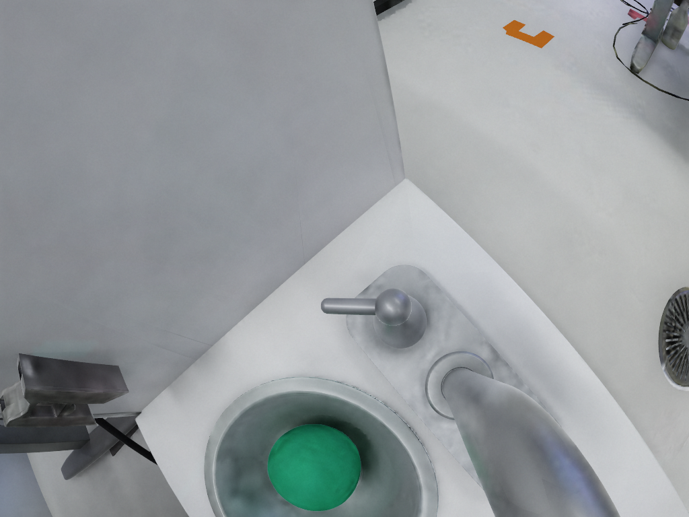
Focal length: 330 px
The estimated depth of the toy faucet at pixel (525, 441) from the camera is 4.5 centimeters.
Comparing the surface at (235, 327) with the green ball at pixel (307, 454), the nearer to the camera is the green ball at pixel (307, 454).
The Euclidean distance from the toy faucet at pixel (525, 441) to the surface at (235, 327) measures 21.1 centimeters.
In camera coordinates, the surface at (455, 483) has a depth of 15.8 centimeters.
The surface at (55, 214) and the surface at (95, 257) differ in depth, and the closer of them is the surface at (55, 214).
The depth of the faucet handle at pixel (400, 320) is 13.6 centimeters.
